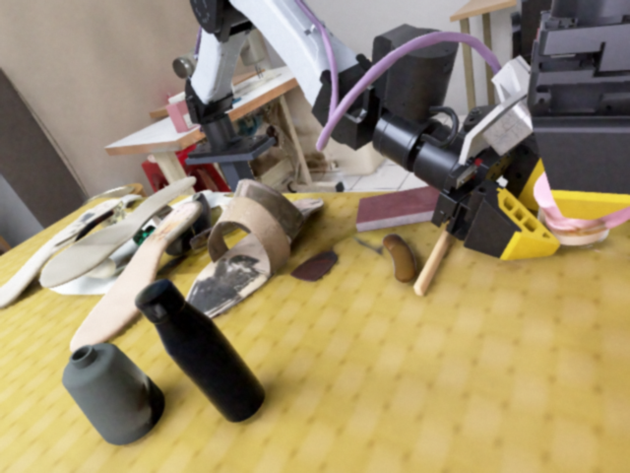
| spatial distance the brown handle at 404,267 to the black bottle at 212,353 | 18 centimetres |
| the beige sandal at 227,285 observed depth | 41 centimetres |
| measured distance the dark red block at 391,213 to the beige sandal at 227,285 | 19 centimetres |
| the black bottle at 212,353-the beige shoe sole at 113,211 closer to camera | the black bottle |
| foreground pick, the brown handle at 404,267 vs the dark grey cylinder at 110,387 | the dark grey cylinder |
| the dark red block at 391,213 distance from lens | 42 centimetres |
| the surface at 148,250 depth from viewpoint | 47 centimetres |
